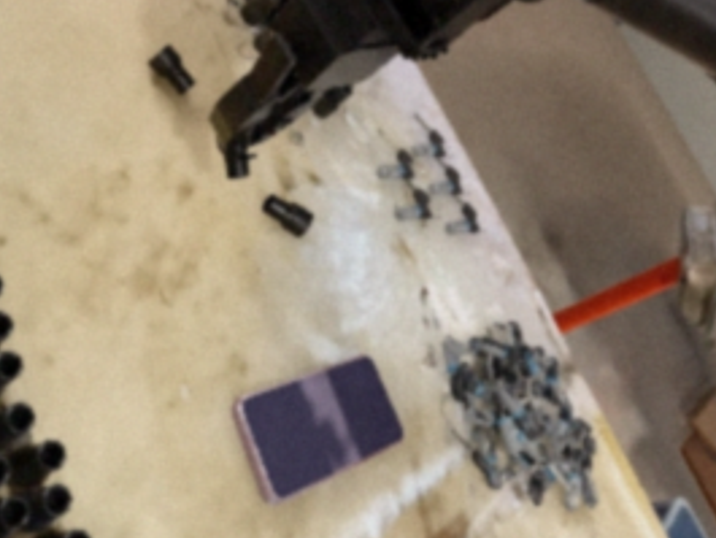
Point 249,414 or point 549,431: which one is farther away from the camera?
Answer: point 549,431
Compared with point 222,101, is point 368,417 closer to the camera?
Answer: no
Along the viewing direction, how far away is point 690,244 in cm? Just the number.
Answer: 169
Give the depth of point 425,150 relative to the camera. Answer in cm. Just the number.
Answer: 93
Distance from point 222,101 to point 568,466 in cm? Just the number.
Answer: 53
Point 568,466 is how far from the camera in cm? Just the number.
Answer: 88
